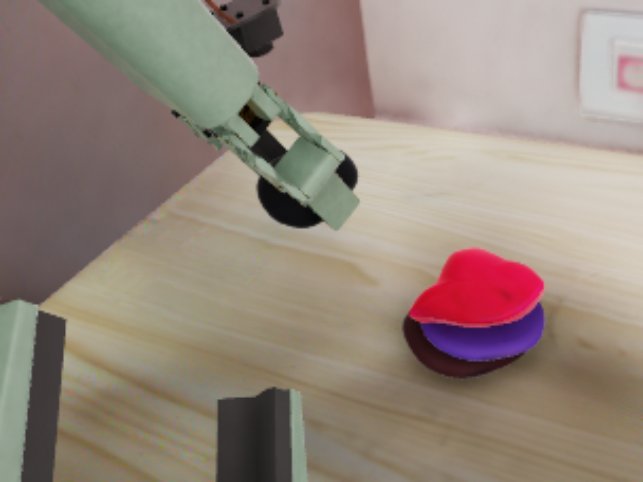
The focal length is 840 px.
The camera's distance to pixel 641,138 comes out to 59.6 cm.
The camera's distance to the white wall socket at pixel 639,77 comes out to 56.5 cm.
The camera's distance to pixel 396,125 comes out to 68.7 cm.
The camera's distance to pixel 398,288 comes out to 51.8 cm.
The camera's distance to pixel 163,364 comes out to 49.5 cm.
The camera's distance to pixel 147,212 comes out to 120.9 cm.
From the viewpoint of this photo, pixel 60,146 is 124.6 cm away.
